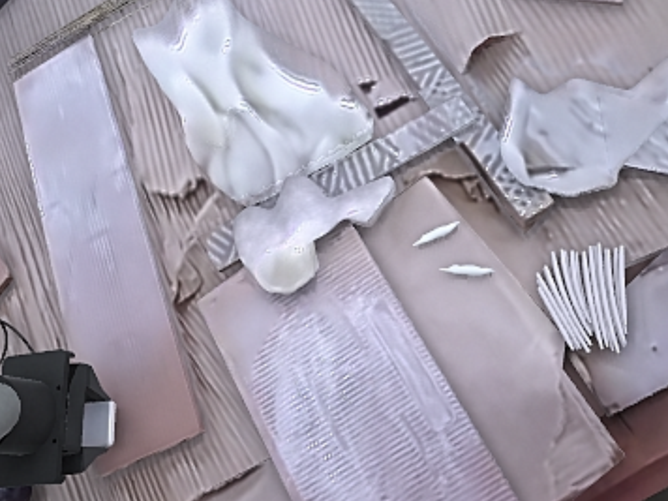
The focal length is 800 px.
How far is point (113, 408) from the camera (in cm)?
72.8
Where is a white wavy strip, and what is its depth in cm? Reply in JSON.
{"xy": [560, 122], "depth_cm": 70.4}
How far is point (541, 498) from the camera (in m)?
0.61
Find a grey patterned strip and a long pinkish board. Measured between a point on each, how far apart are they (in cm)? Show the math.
Grey patterned strip: at (445, 115), depth ≈ 73.3 cm
Long pinkish board: at (91, 152), depth ≈ 85.3 cm
Offset in the image plane ≈ 36.0 cm
Depth offset = 85.3 − 73.3 = 12.0 cm
Total distance = √(offset in the image plane² + depth offset²) = √(36.0² + 12.0²) = 37.9 cm
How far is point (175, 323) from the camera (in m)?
0.76
